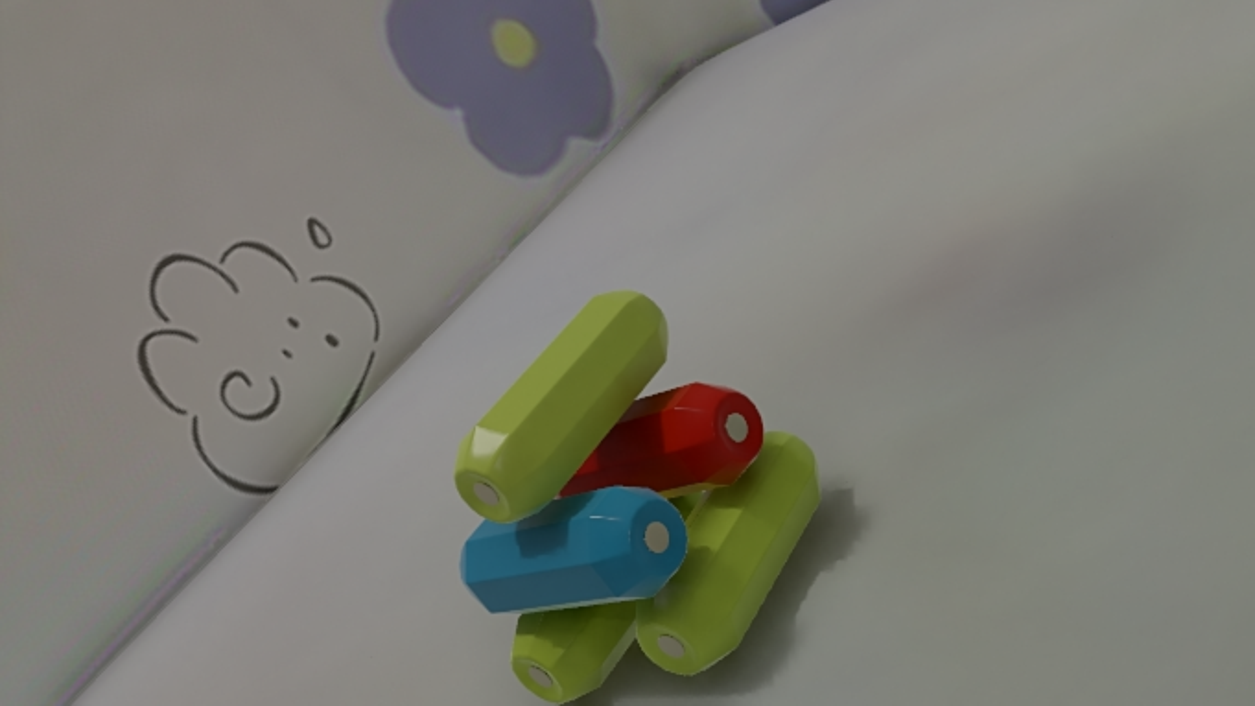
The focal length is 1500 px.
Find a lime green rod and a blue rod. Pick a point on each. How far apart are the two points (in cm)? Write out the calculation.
Lime green rod: at (535, 461), depth ≈ 25.4 cm
Blue rod: at (592, 535), depth ≈ 25.0 cm
Difference across the image ≈ 1.5 cm
Depth difference = 25.4 − 25.0 = 0.4 cm
Total distance = √(difference across the image² + depth difference²) = √(1.5² + 0.4²) = 1.6 cm
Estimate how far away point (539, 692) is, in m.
0.280
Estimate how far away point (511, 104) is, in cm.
67.3
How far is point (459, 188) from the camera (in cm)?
64.4
